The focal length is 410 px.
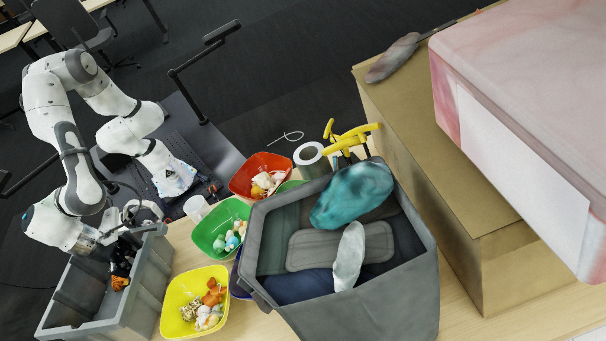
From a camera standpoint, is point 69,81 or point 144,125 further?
point 144,125

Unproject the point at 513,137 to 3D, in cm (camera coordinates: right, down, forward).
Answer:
(29.3, -4.6, 56.3)

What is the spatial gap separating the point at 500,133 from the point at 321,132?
7.756ft

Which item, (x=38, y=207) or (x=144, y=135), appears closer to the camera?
(x=38, y=207)

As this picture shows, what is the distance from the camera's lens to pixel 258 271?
0.89 m

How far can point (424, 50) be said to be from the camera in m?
1.10

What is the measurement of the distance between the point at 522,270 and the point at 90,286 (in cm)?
121.1

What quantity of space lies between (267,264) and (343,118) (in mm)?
2198

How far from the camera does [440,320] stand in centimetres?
93.8

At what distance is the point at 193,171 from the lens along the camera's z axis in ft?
5.69

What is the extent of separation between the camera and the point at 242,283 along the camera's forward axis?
0.86 metres

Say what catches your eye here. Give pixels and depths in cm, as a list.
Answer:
- rust plush elephant [216, 291]: 114.9 cm
- teal cloth [344, 207]: 83.0 cm

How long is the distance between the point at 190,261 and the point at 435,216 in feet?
2.59

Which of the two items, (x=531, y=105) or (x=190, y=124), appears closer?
(x=531, y=105)

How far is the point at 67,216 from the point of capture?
111.0 cm

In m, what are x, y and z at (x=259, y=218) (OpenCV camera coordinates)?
(-0.103, 0.112, 0.957)

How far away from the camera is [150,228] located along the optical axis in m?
1.30

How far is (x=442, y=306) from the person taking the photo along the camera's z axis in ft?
3.14
